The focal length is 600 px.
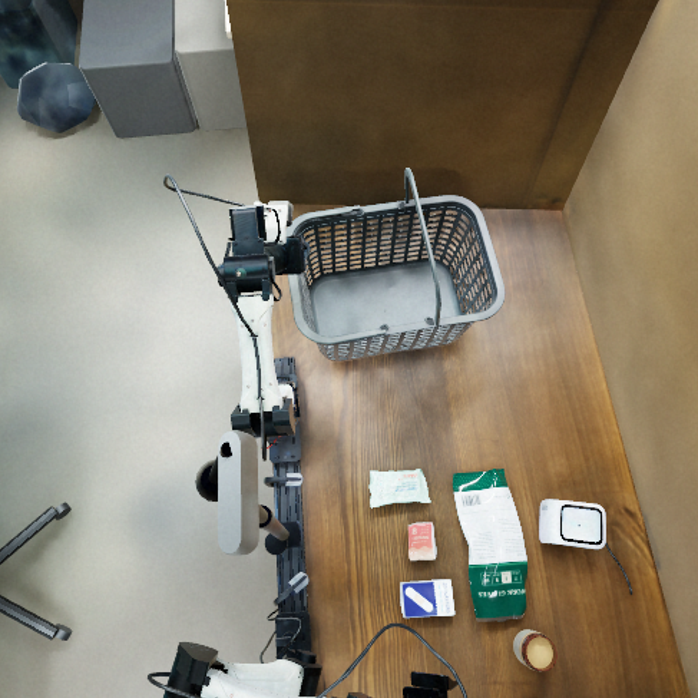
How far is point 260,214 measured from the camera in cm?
95.8

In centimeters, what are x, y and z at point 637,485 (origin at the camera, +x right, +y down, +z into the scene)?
(64.0, 30.1, 136.9)

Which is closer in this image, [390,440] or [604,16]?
[604,16]

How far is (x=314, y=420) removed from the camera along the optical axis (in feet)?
4.620

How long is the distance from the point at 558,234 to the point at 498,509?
2.408ft

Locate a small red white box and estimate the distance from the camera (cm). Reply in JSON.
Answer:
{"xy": [424, 543], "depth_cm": 129.7}

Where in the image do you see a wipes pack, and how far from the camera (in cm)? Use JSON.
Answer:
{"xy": [383, 493], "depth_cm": 132.9}

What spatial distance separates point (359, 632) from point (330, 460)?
352mm

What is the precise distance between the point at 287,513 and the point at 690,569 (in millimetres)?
799

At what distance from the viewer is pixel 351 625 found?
4.175 feet

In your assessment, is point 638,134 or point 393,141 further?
point 393,141

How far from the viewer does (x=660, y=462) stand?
49.06 inches

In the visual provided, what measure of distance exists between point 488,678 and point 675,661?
382 mm

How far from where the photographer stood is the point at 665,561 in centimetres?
128.1

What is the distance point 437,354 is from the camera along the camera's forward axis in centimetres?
146.6

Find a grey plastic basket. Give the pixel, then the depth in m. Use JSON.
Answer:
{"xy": [379, 307], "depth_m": 1.476}

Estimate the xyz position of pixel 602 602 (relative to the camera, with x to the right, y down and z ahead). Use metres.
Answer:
(0.528, 0.526, 1.296)

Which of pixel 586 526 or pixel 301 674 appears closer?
pixel 301 674

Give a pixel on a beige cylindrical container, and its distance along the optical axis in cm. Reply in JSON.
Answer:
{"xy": [531, 649], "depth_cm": 120.6}

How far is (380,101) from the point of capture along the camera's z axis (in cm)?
125.1

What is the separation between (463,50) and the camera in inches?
44.37

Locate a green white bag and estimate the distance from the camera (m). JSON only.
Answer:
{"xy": [492, 569], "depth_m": 1.280}
